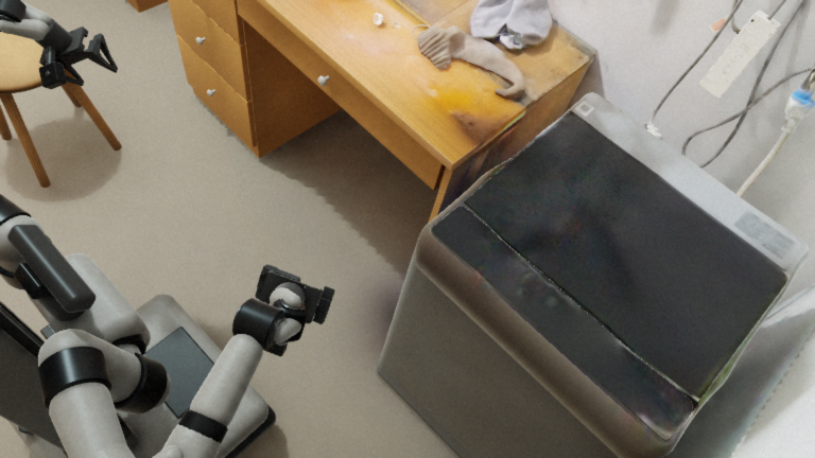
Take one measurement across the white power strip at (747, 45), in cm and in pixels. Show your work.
True size ≈ 17.4 cm
Edges: (710, 92), (768, 19)
Size in the image = √((768 − 710)² + (92 − 19)²) = 93 px
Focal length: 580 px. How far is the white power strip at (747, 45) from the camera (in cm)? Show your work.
Depth = focal length × true size / size in the image = 580 × 17.4 / 93 = 108.5 cm
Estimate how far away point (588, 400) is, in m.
0.978
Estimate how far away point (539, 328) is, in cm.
100.1
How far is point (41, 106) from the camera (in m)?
2.122
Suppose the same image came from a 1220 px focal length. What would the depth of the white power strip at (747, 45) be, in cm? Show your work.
Depth = focal length × true size / size in the image = 1220 × 17.4 / 93 = 228.3 cm
